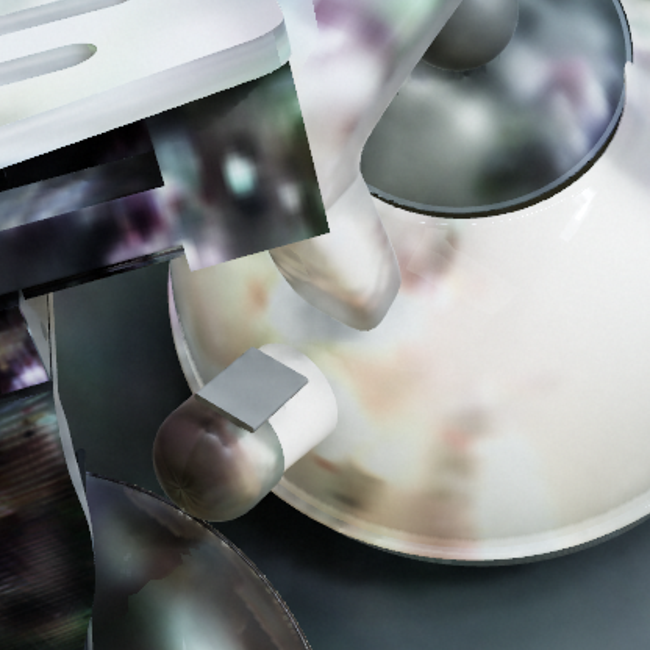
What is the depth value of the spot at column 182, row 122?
5.7 inches from the camera.
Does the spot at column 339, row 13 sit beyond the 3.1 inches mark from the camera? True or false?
true
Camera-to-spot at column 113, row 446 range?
The spot at column 113, row 446 sits about 11.6 inches away.
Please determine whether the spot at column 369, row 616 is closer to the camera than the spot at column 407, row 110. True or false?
false
